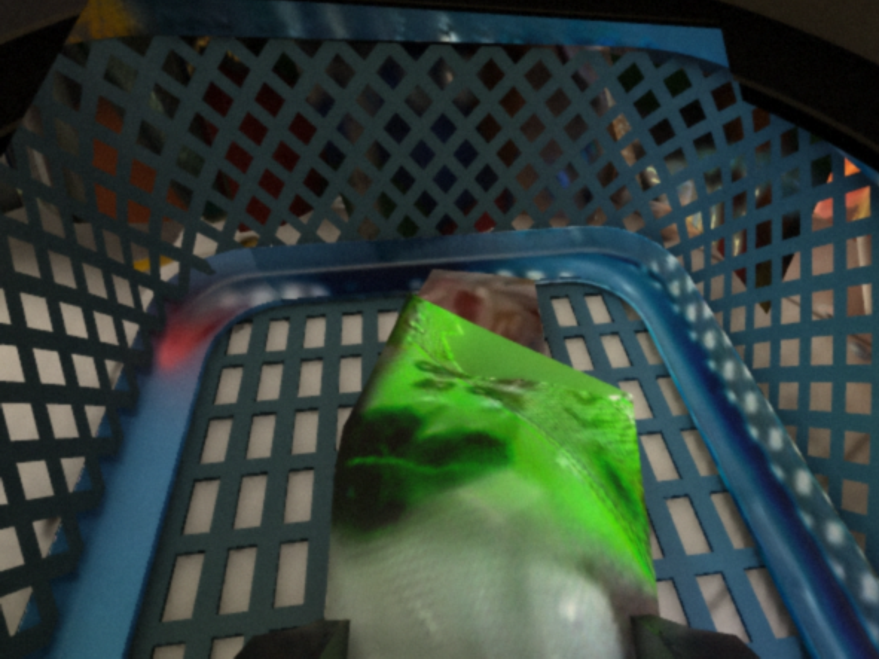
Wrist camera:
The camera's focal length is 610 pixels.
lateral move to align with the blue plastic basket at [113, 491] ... Left: 0.13 m.
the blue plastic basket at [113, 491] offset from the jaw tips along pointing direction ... 0.07 m.
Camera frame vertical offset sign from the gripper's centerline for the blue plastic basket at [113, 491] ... Up.
